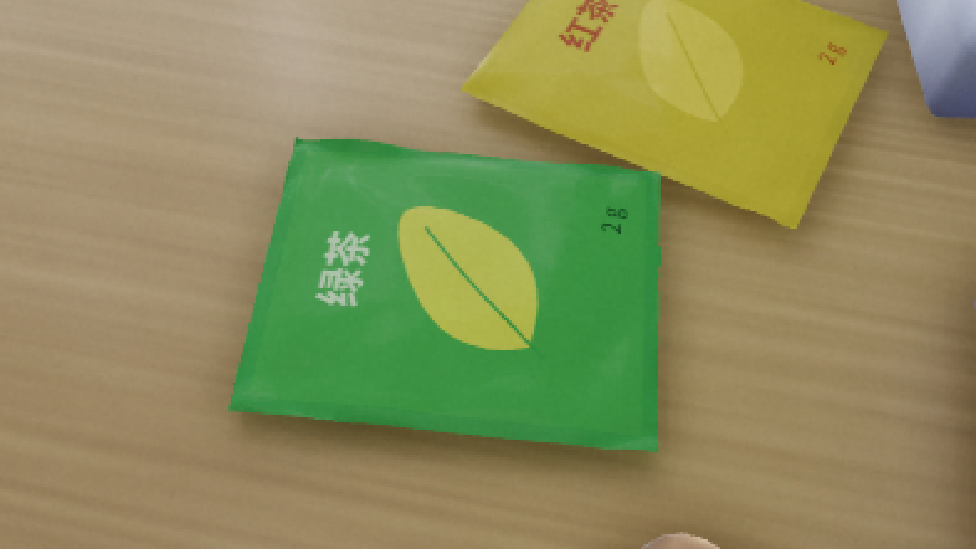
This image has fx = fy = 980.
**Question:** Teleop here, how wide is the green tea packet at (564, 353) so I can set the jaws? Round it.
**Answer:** 3 in

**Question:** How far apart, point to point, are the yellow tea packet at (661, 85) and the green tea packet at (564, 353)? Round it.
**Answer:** 3 in

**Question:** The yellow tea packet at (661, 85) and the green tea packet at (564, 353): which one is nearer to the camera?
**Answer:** the green tea packet

